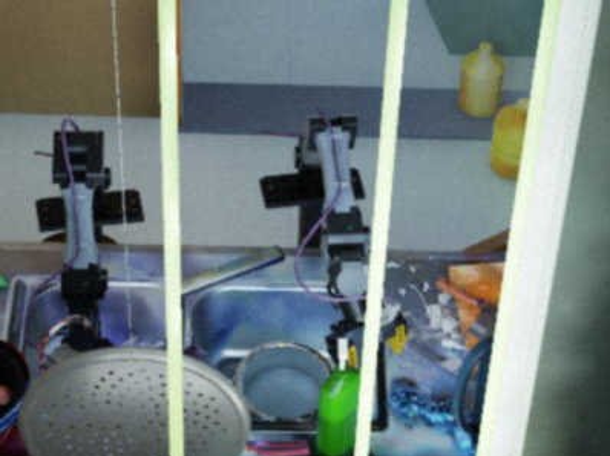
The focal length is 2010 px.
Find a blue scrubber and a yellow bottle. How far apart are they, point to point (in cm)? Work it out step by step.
Blue scrubber: pixel (408, 403), depth ≈ 380.3 cm
Yellow bottle: pixel (480, 80), depth ≈ 550.4 cm
Gap in the image plane ≈ 78.7 cm
Depth gap = 550.4 - 380.3 = 170.1 cm
Distance = √(gap in the image plane² + depth gap²) = √(78.7² + 170.1²) = 187.4 cm
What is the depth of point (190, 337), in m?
3.904
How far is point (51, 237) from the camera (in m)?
4.800
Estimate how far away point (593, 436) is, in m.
3.271
